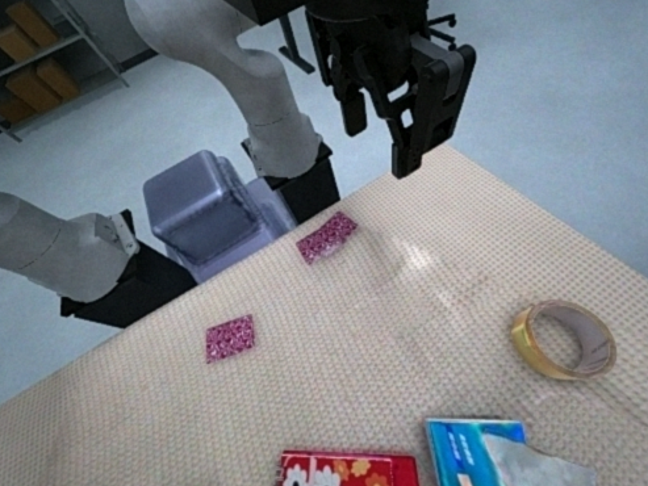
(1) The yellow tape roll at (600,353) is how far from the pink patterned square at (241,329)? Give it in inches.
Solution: Approx. 19.3 in
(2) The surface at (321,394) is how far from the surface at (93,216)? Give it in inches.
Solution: Approx. 23.9 in
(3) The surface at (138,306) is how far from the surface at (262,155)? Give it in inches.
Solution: Approx. 18.2 in
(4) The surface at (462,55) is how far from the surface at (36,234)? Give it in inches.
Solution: Approx. 25.1 in
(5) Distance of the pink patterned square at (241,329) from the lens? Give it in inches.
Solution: Approx. 18.8 in
